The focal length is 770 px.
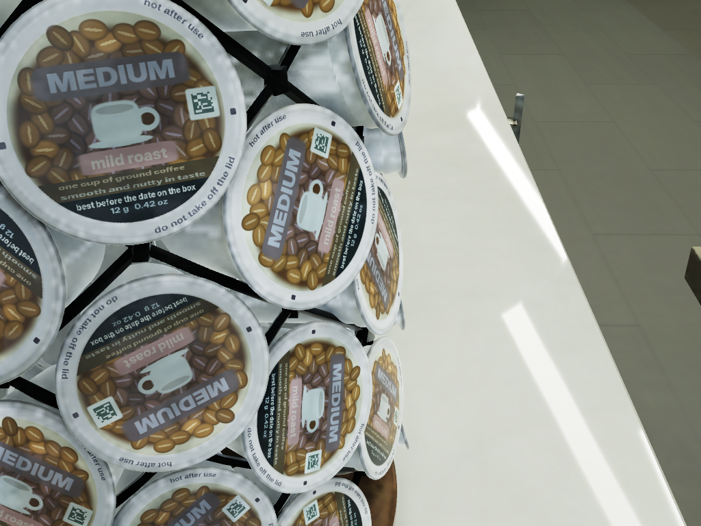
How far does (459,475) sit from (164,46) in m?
0.257

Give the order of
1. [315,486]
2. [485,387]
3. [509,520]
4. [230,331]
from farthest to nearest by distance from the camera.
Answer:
[485,387] → [509,520] → [315,486] → [230,331]

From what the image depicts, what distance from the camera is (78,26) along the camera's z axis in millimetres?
146

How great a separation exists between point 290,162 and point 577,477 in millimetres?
235

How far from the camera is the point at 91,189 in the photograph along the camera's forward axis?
6.02 inches

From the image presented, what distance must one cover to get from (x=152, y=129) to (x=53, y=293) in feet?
0.135

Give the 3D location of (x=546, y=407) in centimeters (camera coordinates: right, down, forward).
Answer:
(9.8, 7.3, 38.8)

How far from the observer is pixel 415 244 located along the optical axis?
529mm

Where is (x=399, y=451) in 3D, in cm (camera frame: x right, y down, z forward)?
(2.3, 8.8, 36.3)

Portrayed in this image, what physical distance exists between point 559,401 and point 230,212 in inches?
10.60

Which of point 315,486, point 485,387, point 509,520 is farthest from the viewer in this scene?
point 485,387

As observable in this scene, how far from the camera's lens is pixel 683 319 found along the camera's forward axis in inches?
75.95

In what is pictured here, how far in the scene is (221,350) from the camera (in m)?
0.189

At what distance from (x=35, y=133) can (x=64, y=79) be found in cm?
1.2

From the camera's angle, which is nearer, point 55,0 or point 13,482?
point 55,0

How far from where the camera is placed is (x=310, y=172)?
0.189m

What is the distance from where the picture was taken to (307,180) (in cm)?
18.8

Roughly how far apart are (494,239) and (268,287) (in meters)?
0.371

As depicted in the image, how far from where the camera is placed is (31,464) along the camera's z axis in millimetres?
194

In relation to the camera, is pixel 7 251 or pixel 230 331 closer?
pixel 7 251

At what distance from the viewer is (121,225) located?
15.7 cm

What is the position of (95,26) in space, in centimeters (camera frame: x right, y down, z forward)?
(-4.8, -4.5, 14.7)

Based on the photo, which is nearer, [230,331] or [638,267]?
[230,331]
